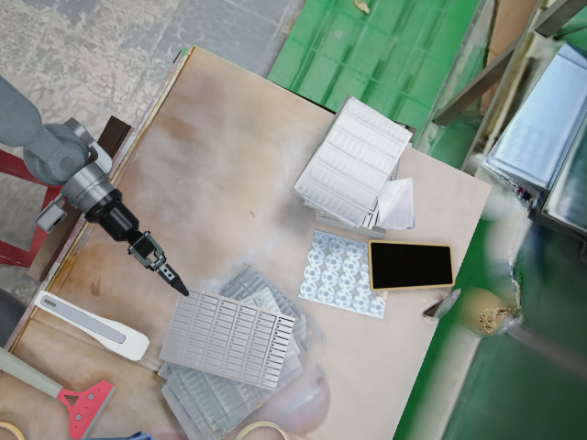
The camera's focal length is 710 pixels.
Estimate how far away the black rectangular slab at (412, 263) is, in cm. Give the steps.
Real span ≈ 15.7 cm
Edge pixels: (368, 266), (453, 261)
Span in pixels = √((453 - 368)² + (266 - 261)²) = 85 px
Distance = focal length · real span / span in pixels = 710 · 15.7 / 85 = 131.1 cm
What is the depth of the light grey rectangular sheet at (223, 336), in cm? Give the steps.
Real span ≈ 19.2 cm
Edge pixels: (169, 321), (285, 354)
Span in pixels = √((285 - 169)² + (354 - 321)²) = 121 px
Distance = focal length · real span / span in pixels = 710 · 19.2 / 121 = 112.7 cm
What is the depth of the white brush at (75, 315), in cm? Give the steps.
Real span ≈ 19.2 cm
Edge pixels: (36, 296), (145, 351)
Span in pixels = √((145 - 36)² + (351 - 296)²) = 122 px
Distance = focal length · real span / span in pixels = 710 · 19.2 / 122 = 111.7 cm
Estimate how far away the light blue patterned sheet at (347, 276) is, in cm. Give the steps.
Real span ≈ 12.5 cm
Edge pixels: (339, 307), (357, 240)
Span in pixels = √((357 - 339)² + (307 - 240)²) = 69 px
Distance = focal length · real span / span in pixels = 710 · 12.5 / 69 = 128.6 cm
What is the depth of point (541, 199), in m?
1.36
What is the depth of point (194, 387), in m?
1.14
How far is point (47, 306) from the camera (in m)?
1.12
